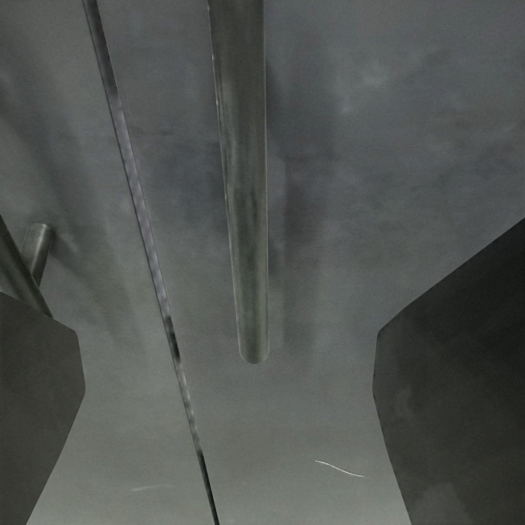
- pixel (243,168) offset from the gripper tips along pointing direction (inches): 3
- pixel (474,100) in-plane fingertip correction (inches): right 3, then up 1
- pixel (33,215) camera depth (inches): 9
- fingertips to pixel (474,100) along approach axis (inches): 4
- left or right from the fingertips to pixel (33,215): left
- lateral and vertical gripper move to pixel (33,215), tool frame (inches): left 3, then down 1
